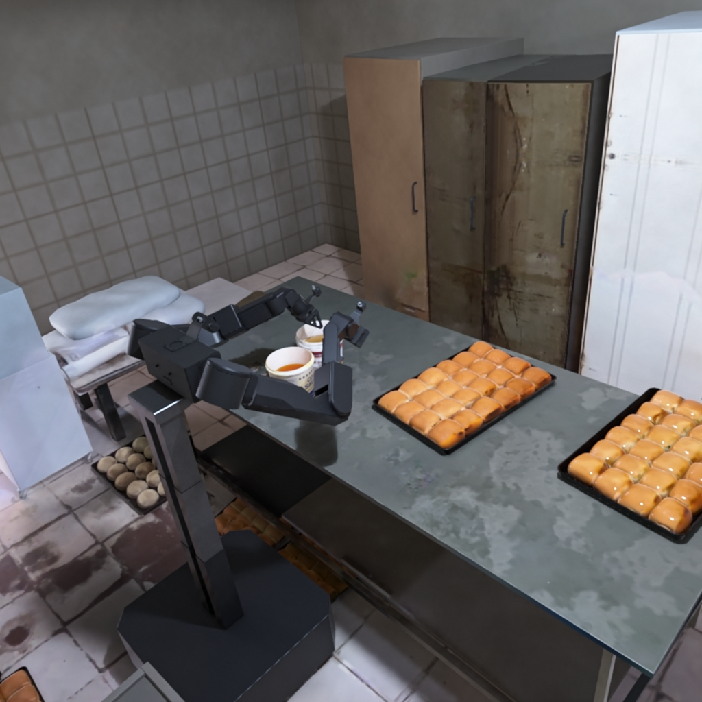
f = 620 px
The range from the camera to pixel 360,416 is 2.2 m.
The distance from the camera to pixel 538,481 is 1.8 m.
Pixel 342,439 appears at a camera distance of 2.1 m.
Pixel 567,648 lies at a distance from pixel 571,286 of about 1.6 m.
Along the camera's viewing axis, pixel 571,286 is 2.9 m out.
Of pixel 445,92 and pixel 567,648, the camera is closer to pixel 567,648.
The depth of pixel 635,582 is 1.5 m.
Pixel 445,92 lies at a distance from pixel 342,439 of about 1.8 m.
